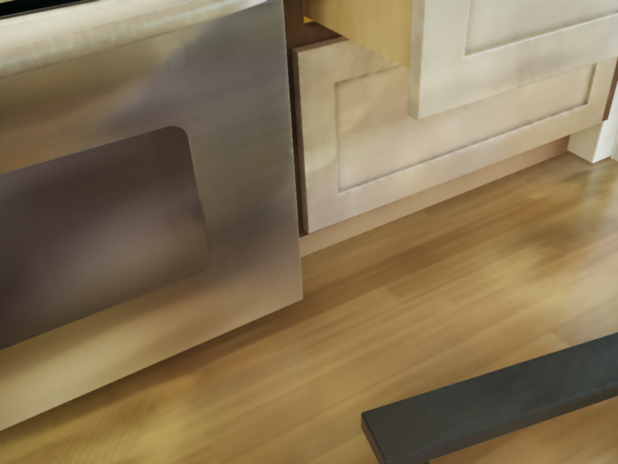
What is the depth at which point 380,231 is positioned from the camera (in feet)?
3.971

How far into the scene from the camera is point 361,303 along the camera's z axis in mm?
1052

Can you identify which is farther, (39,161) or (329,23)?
(329,23)

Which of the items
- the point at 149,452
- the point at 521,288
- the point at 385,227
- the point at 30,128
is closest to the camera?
the point at 30,128

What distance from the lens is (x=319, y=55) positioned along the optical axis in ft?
2.776

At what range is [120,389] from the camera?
92.9 cm

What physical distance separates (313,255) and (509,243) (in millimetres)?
363

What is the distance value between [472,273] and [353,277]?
20.6 centimetres

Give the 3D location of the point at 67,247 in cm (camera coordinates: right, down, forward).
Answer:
(-27.7, 1.8, 72.3)

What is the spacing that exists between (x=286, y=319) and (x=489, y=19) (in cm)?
57.6

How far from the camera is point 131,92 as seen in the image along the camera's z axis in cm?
66.9

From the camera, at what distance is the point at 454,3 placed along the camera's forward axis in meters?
0.594

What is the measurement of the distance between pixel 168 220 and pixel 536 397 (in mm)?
503

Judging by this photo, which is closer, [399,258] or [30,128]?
[30,128]

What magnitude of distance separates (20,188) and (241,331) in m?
0.452

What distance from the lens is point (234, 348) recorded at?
98.4 centimetres

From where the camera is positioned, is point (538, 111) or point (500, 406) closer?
point (500, 406)

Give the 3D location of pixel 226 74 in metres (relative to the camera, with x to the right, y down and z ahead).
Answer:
(-0.094, -0.180, 0.715)

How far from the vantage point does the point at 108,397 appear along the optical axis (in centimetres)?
91.9

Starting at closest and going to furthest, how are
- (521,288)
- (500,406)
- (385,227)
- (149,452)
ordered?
(500,406)
(149,452)
(521,288)
(385,227)

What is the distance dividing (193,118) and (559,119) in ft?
2.510

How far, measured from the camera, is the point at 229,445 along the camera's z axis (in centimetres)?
84.3

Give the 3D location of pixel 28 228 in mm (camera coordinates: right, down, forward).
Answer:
(-307, -4, 686)
